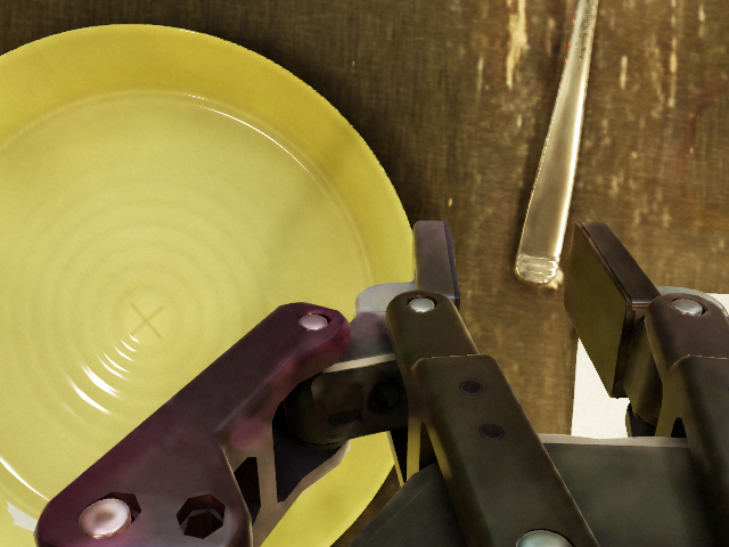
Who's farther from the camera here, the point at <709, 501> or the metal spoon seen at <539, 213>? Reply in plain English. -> The metal spoon seen at <539, 213>.
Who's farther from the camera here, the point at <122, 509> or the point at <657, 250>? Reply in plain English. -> The point at <657, 250>.
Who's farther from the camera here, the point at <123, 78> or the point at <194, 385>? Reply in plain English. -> The point at <123, 78>.
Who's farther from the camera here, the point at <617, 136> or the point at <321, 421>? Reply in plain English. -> The point at <617, 136>.
